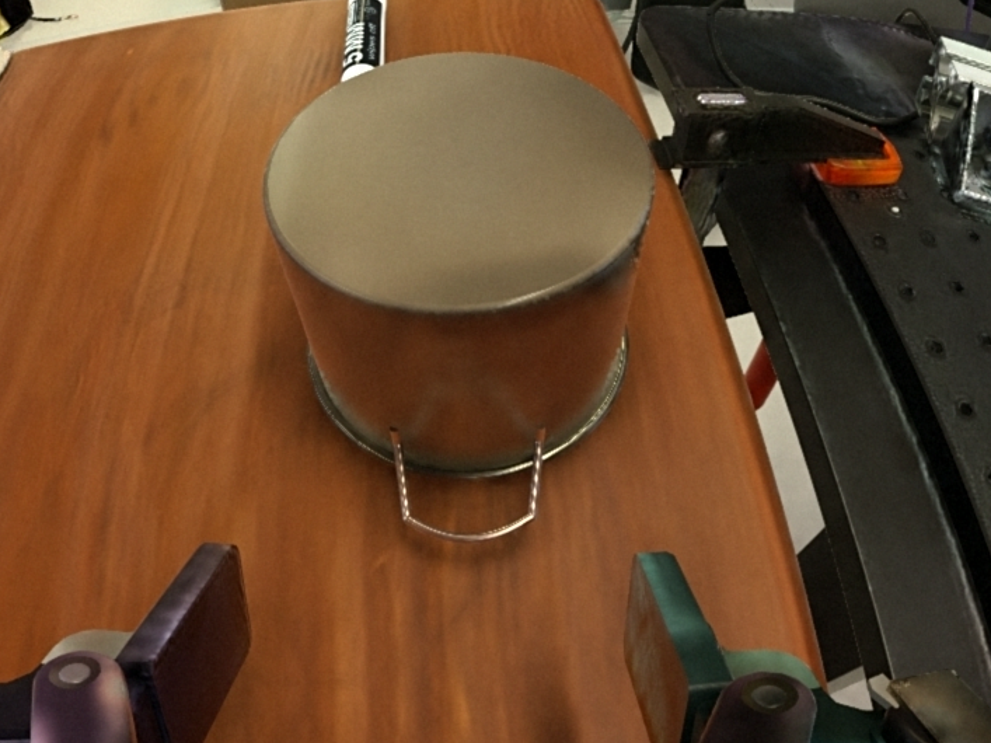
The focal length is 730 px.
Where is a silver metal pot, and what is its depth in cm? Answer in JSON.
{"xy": [461, 264], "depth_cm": 14.2}
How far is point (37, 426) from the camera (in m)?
0.197
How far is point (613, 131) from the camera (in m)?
0.168
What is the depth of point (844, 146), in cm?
26.7
